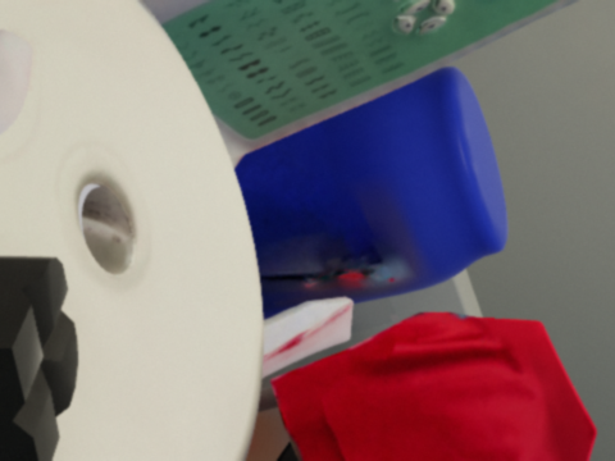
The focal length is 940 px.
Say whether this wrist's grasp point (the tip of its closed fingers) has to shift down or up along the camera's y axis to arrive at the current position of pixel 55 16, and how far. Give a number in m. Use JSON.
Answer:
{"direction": "up", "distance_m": 0.048}

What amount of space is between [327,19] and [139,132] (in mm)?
174

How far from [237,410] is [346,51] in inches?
8.23

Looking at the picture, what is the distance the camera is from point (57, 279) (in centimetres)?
9.7

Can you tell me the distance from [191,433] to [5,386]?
103 millimetres

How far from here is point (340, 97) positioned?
1.351 feet

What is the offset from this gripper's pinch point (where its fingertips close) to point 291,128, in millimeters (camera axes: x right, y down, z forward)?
(-21, -54, 324)

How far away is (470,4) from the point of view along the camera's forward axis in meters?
0.370

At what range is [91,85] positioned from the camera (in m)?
0.185

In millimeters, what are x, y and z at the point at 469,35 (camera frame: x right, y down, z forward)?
(68, -81, 390)

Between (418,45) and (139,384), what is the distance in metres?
0.250

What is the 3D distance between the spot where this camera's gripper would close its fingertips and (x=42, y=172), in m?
0.087

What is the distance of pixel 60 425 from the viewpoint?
15.0 centimetres

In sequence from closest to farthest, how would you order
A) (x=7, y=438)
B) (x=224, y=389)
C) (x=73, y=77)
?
1. (x=7, y=438)
2. (x=73, y=77)
3. (x=224, y=389)

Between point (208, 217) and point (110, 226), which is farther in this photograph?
point (208, 217)

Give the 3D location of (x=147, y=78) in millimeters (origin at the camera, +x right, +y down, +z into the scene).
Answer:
(-35, -33, 206)

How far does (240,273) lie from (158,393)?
0.050 m

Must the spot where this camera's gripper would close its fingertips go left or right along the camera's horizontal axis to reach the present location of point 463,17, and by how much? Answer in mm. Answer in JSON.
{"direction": "right", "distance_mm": 49}

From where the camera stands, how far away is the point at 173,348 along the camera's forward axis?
0.188 metres

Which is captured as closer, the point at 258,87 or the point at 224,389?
the point at 224,389

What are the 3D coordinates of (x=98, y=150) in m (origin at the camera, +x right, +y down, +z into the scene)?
(-0.040, -0.015, 0.182)

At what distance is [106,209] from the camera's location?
0.609ft

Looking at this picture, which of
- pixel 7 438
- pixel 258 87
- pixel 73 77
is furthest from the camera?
pixel 258 87

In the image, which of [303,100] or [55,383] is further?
[303,100]

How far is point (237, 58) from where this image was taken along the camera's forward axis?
366mm

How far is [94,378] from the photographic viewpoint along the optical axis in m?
0.162

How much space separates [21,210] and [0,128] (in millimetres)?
14
